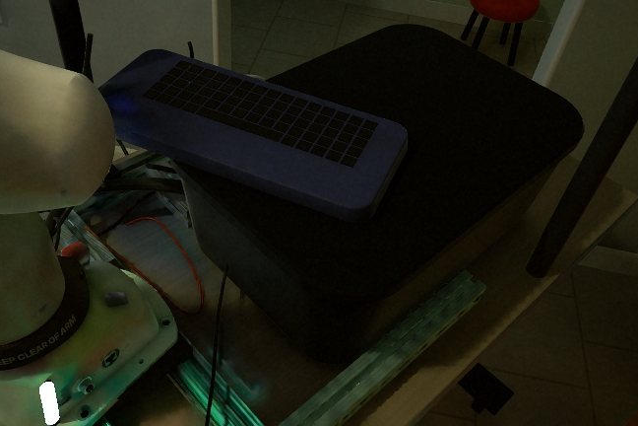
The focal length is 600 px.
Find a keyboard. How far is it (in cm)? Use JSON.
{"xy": [241, 141], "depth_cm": 70.2}
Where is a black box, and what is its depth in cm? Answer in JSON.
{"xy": [356, 286], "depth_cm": 59.9}
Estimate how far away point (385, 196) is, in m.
0.692
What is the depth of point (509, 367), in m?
1.616
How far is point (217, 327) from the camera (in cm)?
71.9
